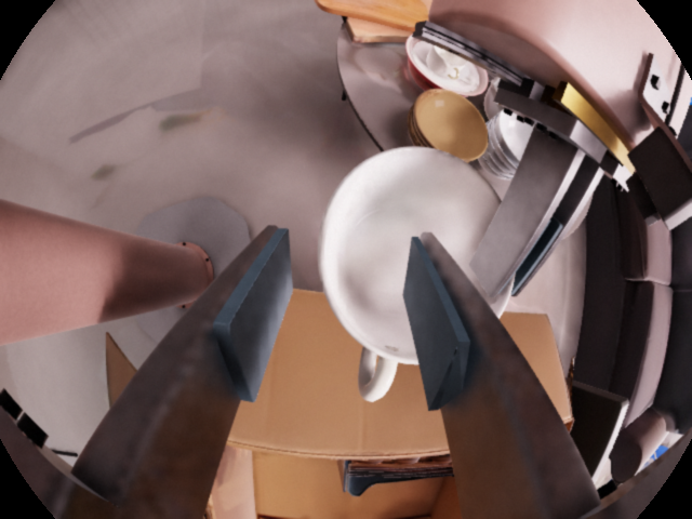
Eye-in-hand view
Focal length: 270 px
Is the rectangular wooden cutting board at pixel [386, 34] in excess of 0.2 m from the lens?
yes

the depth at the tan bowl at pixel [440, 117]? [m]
0.385

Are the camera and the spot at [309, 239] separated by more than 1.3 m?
no

